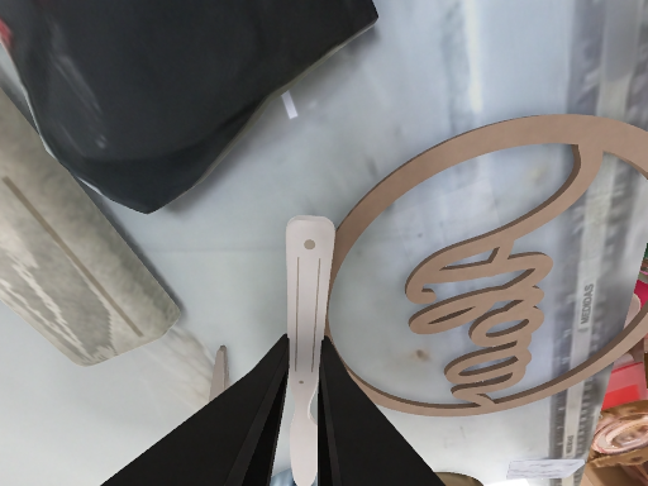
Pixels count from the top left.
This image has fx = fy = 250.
Depth aside, aligning with the white paper note located at 539,466 needs a move of 189 mm to the right and 167 mm down.
Lining up the fingers on the brown wooden ring sign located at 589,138 means moving them 105 mm to the right and 85 mm up.
In the pointing direction, the distance still to close between the jaws and the white paper note located at 539,466 is 43 mm.
